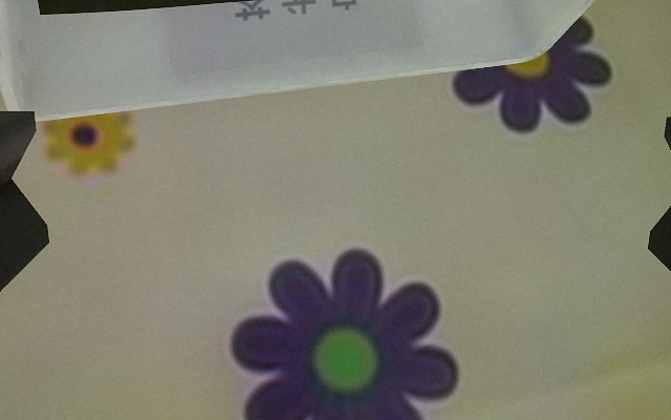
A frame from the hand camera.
Input: tool tip to the point at <501, 35>, distance please
Output: About 13.6 centimetres from the point at <501, 35>.
Input: Along the gripper's pointing direction, would the point at <254, 67> lie beyond a 20 centimetres advance?
Output: No.
Input: How far must the jaws travel forward to reach the level of the point at <182, 43>?
Output: The point at <182, 43>: 9.6 centimetres.
Input: How far to the left or right of where the gripper is pointing is the point at <182, 43>?
Output: 4.6 centimetres to the left to line up with the point at <182, 43>.
Input: How far left or right should I steer the arm to line up with the point at <254, 67>?
Output: Just about 2.6 centimetres to the left.
